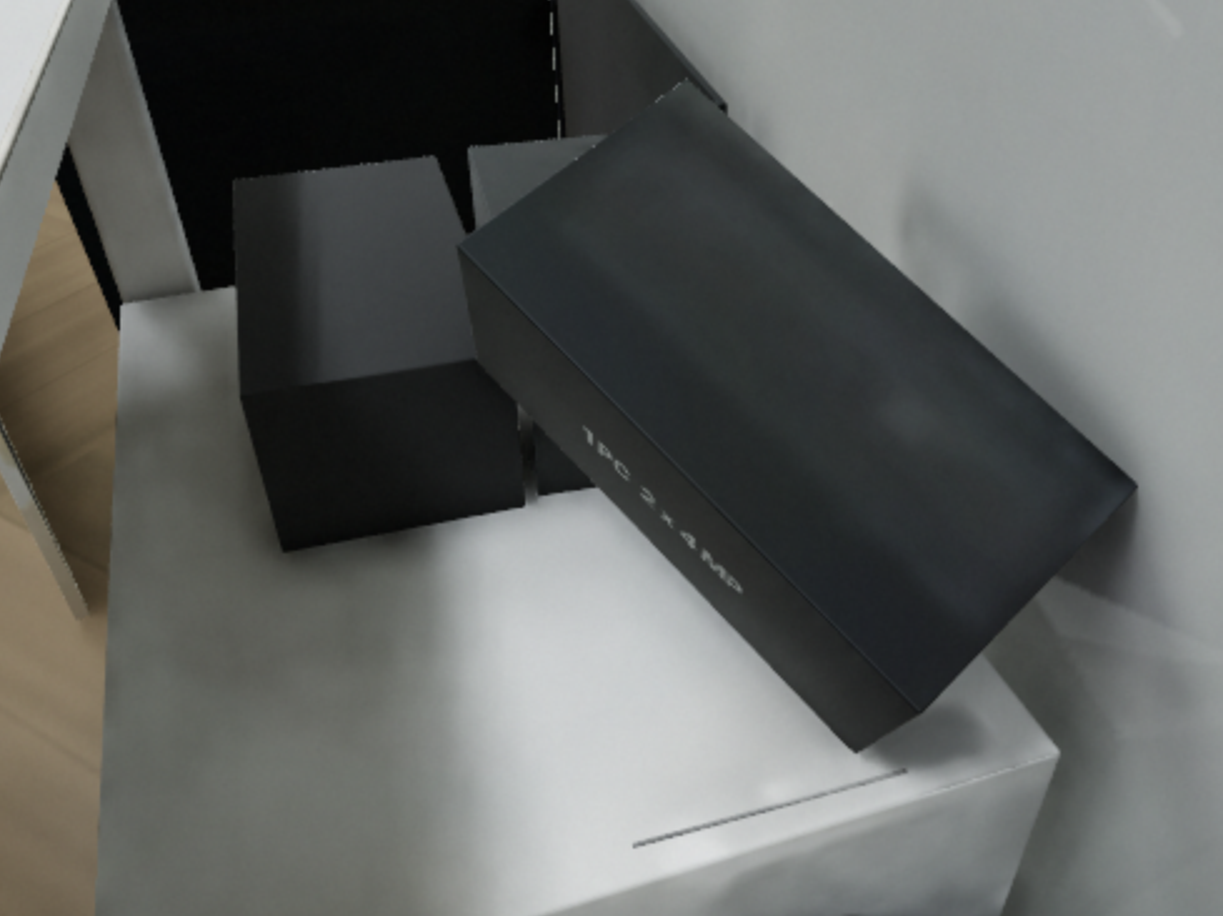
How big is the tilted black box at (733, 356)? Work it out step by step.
Actual size ≈ 19.6 cm
Endpoints: (553, 175), (1005, 628)
Size in pixels = √((1005 − 553)² + (628 − 175)²) = 640 px
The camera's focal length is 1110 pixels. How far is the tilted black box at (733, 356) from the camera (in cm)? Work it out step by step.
Depth = focal length × actual size / size in pixels = 1110 × 19.6 / 640 = 34.0 cm
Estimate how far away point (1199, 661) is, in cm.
31.3
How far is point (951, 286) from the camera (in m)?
0.418
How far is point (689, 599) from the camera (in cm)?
42.8
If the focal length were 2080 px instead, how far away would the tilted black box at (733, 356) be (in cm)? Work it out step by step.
Depth = focal length × actual size / size in pixels = 2080 × 19.6 / 640 = 63.7 cm
